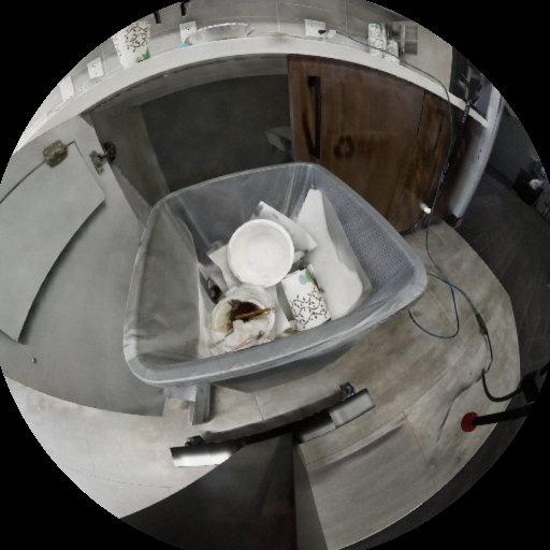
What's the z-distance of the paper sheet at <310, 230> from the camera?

about 45.3 cm

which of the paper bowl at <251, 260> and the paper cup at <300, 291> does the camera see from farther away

the paper bowl

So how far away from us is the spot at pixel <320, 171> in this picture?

about 38.6 cm

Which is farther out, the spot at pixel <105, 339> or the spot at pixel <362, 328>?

the spot at pixel <105, 339>

